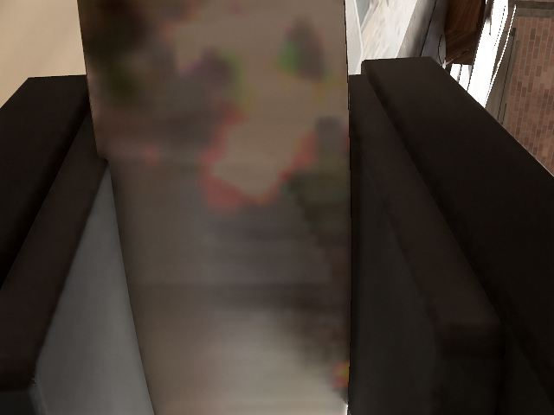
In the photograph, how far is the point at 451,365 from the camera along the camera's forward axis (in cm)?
3.0

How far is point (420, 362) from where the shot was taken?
33 mm

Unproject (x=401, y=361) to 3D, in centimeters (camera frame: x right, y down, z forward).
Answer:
(0.7, 0.9, 3.7)

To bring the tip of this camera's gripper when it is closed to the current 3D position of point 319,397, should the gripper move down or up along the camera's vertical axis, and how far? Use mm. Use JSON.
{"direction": "down", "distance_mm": 17}

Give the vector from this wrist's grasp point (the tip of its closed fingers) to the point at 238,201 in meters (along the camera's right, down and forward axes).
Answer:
(0.001, 0.000, -0.019)

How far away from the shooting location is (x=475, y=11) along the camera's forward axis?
2.519 ft

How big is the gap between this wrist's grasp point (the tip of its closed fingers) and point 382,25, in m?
0.395

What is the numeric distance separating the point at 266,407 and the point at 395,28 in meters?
0.433

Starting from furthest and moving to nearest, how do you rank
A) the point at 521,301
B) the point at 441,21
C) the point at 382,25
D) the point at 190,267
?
the point at 441,21, the point at 382,25, the point at 190,267, the point at 521,301

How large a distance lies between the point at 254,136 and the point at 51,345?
0.069 ft

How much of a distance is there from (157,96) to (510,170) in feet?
0.076

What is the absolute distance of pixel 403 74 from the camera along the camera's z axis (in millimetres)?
56

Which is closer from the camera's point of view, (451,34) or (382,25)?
(382,25)

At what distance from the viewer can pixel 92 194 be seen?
0.041 meters

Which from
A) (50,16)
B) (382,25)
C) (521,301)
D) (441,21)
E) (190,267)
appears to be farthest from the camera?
(441,21)

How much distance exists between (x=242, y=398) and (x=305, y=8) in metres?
0.033

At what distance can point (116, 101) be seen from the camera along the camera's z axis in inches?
1.76

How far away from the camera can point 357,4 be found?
0.364 meters

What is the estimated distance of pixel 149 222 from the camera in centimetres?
4.8

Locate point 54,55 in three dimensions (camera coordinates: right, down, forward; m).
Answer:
(-0.052, -0.036, 0.156)

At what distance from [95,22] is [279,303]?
0.080ft

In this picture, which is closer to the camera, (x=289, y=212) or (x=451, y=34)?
(x=289, y=212)

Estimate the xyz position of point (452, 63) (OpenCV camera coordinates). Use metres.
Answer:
(0.215, -0.177, 0.817)

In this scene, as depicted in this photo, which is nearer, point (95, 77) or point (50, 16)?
point (95, 77)

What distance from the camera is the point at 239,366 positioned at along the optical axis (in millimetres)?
55

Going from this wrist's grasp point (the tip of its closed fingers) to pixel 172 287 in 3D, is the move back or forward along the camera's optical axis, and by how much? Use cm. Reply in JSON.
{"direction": "back", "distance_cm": 1.6}

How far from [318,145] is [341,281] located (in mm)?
11
